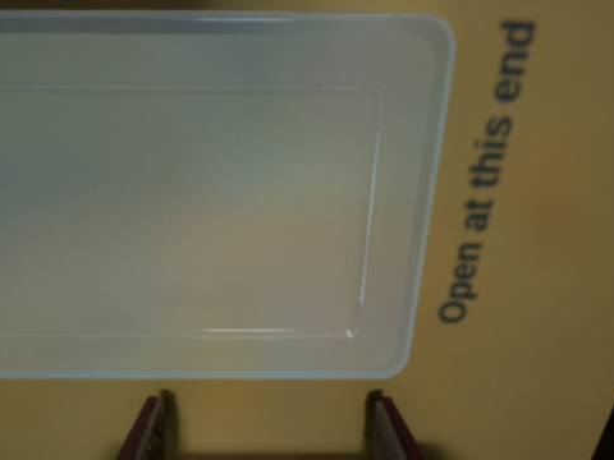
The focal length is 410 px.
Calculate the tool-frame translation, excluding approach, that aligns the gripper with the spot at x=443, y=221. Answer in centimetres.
5.8 centimetres to the right; 7.5 centimetres up
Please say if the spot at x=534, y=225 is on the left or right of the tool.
right
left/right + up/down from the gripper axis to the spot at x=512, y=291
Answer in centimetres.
8.7 centimetres to the right; 4.8 centimetres up
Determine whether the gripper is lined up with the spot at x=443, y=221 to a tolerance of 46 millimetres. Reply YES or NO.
NO
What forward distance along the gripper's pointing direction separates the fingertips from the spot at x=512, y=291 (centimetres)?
approx. 0.9 centimetres
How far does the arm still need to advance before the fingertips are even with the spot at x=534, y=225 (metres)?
approx. 0.007 metres
